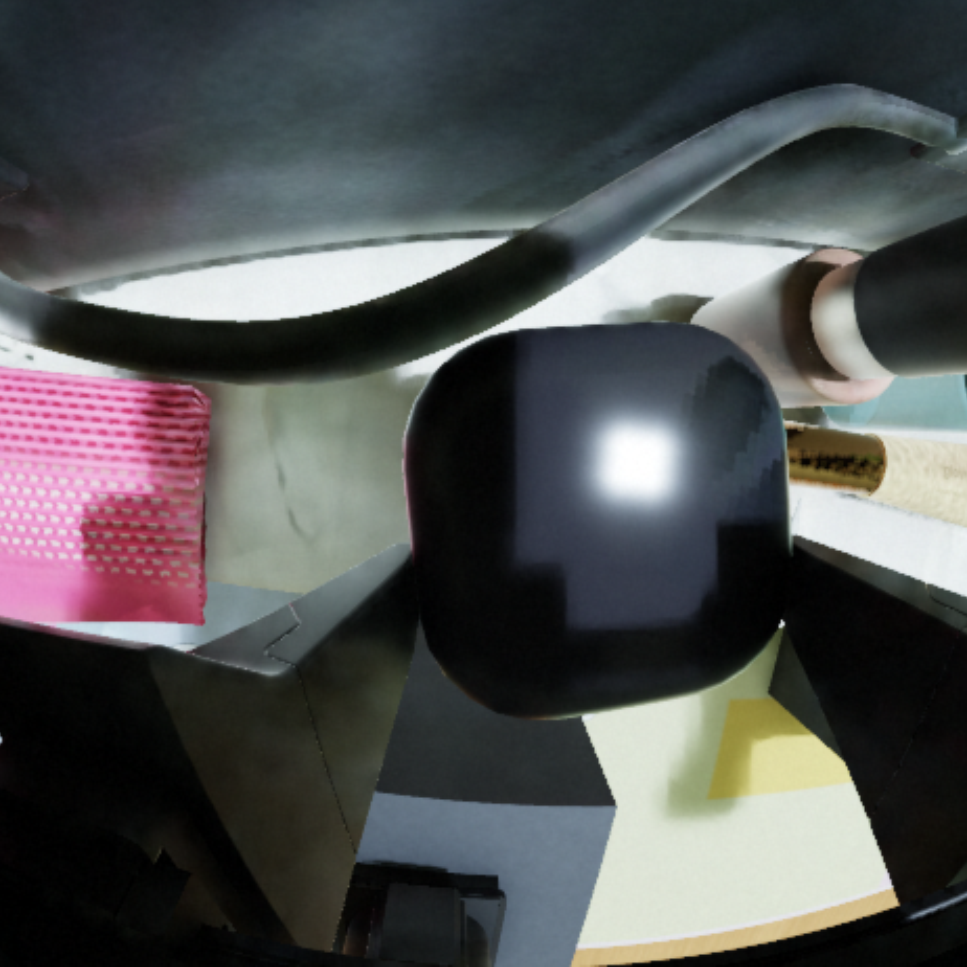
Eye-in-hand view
What is the fingertip distance to the tube at 928,471 (centimetres)? Reply in plain English. Answer: The tube at 928,471 is located 14.2 centimeters from the end effector's fingertips.
